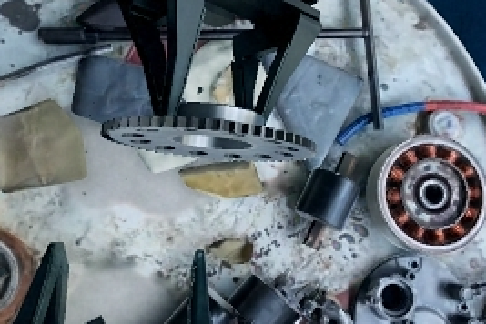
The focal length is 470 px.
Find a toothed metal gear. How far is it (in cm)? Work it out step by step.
Position in the image: (246, 131)
Endpoints: (107, 121), (312, 140)
Apparent size = √((312 − 107)² + (140 − 121)²) = 206 px
Actual size ≈ 10.2 cm
Distance = focal length × actual size ÷ apparent size = 470 × 10.2 ÷ 206 = 23.3 cm
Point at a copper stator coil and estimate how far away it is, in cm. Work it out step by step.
Position in the image: (434, 201)
Endpoints: (427, 134), (427, 253)
Apparent size = 253 − 134 = 119 px
Actual size ≈ 10.6 cm
Distance = focal length × actual size ÷ apparent size = 470 × 10.6 ÷ 119 = 41.9 cm
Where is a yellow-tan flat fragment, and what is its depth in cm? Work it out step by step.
Position in the image: (228, 182)
Endpoints: (185, 184), (258, 176)
Apparent size = √((258 − 185)² + (184 − 176)²) = 73 px
Actual size ≈ 6.5 cm
Distance = focal length × actual size ÷ apparent size = 470 × 6.5 ÷ 73 = 41.8 cm
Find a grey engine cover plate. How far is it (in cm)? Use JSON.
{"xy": [408, 306], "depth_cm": 41.8}
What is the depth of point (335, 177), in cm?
39.9
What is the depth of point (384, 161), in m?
0.421
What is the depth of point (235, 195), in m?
0.423
